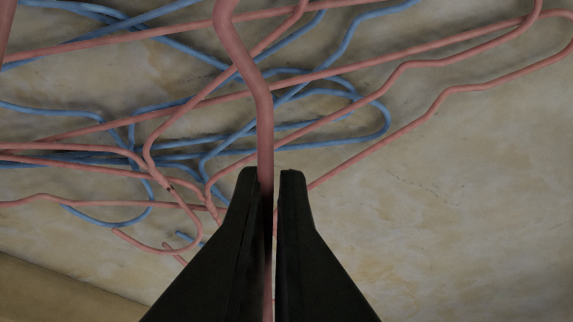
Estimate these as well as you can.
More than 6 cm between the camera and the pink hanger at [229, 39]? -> Yep.
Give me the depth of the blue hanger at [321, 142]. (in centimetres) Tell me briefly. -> Approximately 36.8 cm.
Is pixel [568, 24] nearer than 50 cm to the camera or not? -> Yep.
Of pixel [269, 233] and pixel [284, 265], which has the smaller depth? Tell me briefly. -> Looks like pixel [284, 265].
